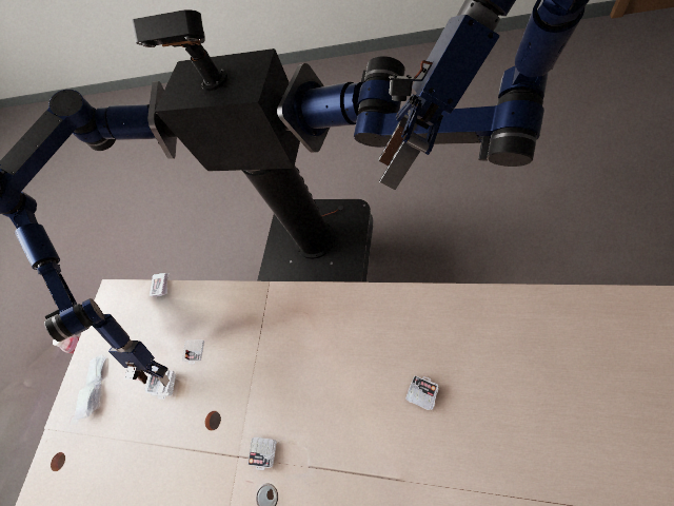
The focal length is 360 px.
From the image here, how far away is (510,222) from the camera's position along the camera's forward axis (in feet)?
6.17

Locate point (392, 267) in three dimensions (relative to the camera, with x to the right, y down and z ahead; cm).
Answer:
(29.7, 7.6, 193.2)

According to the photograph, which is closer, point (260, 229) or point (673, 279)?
point (673, 279)

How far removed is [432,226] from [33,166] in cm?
168.1

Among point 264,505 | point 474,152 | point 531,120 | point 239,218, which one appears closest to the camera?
point 531,120

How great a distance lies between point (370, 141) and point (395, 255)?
121.1cm

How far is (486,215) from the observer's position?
193.1 cm

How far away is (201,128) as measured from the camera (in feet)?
3.06

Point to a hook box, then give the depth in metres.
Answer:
(418, 391), 0.943 metres

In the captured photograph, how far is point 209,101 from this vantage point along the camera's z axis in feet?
2.84

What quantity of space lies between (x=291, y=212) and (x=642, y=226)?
1684 mm

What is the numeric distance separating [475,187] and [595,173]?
59.7cm

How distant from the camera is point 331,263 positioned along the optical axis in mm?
1594

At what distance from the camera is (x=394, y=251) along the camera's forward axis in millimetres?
1968

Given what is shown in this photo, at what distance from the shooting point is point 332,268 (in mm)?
1582

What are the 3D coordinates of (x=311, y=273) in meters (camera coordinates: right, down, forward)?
(-0.115, 0.091, 1.596)

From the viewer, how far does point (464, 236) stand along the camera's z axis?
6.262 ft

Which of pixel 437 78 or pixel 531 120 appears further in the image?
pixel 531 120
